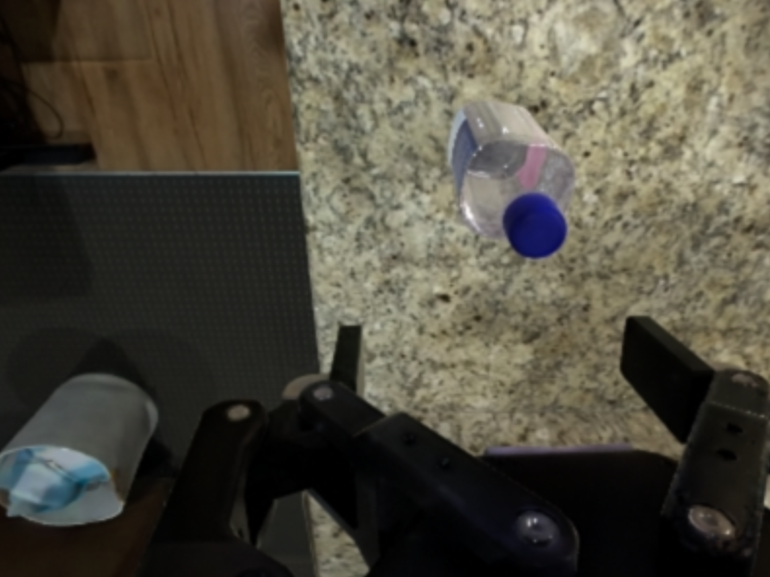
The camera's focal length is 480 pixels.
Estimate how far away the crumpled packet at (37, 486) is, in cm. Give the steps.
Actual size ≈ 24.1 cm
Edge pixels: (9, 490), (85, 481)
Size in pixels = √((85 − 9)² + (490 − 481)²) = 77 px
Depth = focal length × actual size / size in pixels = 480 × 24.1 / 77 = 150.2 cm
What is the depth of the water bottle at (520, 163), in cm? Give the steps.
Actual size ≈ 7.0 cm
Edge pixels: (454, 178), (566, 154)
Size in pixels = √((566 − 454)² + (178 − 154)²) = 115 px
Depth = focal length × actual size / size in pixels = 480 × 7.0 / 115 = 29.2 cm
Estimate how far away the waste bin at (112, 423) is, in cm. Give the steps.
Actual size ≈ 36.4 cm
Edge pixels: (25, 423), (134, 477)
Size in pixels = √((134 − 25)² + (477 − 423)²) = 122 px
Depth = focal length × actual size / size in pixels = 480 × 36.4 / 122 = 143.2 cm
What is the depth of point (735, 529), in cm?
7.0
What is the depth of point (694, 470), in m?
0.080
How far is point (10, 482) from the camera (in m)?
1.495
